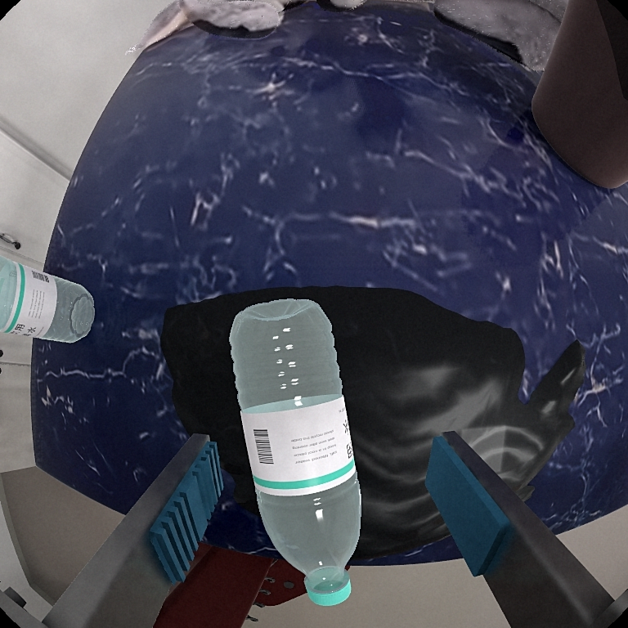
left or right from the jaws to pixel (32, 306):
left
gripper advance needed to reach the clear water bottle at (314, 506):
0.037 m
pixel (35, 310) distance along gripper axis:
0.088 m
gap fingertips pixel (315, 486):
0.058 m
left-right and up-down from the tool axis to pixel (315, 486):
left by 0.003 m and down by 0.042 m
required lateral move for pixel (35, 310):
left
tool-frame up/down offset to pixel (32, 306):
up by 0.051 m
